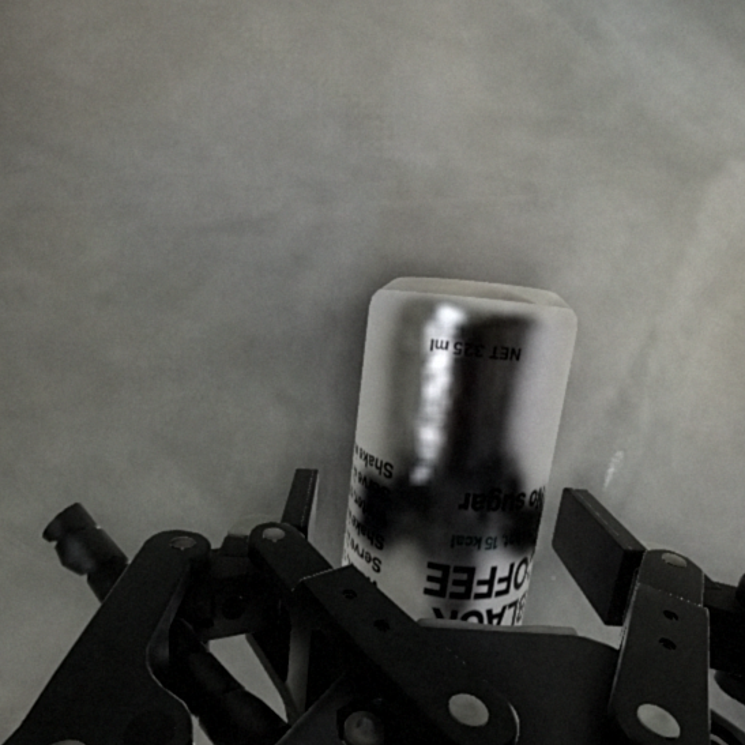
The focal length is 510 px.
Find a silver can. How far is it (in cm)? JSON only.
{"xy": [444, 364], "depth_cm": 12.1}
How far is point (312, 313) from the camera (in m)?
0.164
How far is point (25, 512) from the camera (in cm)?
15.5
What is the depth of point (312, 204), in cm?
15.7
